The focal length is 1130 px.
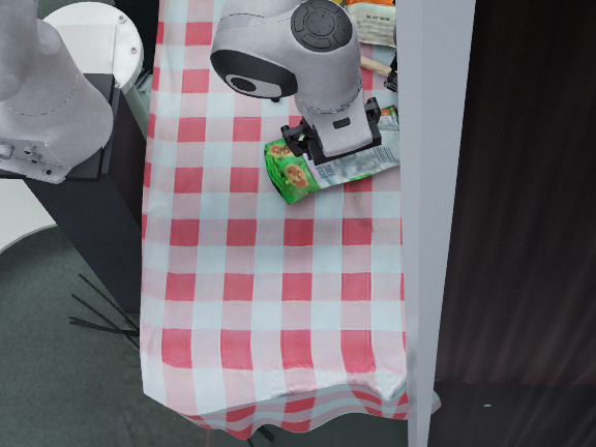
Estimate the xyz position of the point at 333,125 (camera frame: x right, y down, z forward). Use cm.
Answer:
(4.4, -12.1, 139.8)

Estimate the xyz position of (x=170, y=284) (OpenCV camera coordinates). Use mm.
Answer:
(-178, 84, 1570)

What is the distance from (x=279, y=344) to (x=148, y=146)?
0.360 metres

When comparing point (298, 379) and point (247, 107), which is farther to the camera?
point (247, 107)

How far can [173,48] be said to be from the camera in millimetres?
1709

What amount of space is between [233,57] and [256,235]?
13.37 inches

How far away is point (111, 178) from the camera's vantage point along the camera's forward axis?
1663 millimetres

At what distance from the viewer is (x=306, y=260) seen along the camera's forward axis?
1.566 metres

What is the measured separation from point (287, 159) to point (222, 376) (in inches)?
12.47

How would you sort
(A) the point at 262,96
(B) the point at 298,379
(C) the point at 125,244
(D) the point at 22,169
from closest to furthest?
(A) the point at 262,96 < (B) the point at 298,379 < (D) the point at 22,169 < (C) the point at 125,244

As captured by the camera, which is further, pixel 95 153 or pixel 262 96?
pixel 95 153

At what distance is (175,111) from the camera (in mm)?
1669

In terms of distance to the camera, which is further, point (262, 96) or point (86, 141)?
point (86, 141)

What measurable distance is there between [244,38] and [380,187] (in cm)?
37.2

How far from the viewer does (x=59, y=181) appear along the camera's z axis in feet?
5.343

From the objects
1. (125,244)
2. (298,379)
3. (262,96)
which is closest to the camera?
(262,96)

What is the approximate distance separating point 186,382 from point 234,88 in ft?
1.402

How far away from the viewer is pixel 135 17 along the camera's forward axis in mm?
2194

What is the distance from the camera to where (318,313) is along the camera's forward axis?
1.537 metres

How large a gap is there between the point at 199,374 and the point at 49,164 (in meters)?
0.380

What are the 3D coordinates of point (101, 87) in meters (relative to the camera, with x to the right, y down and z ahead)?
(-0.292, -0.203, 1.677)

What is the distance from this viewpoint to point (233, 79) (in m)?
1.346

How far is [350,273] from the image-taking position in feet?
5.098
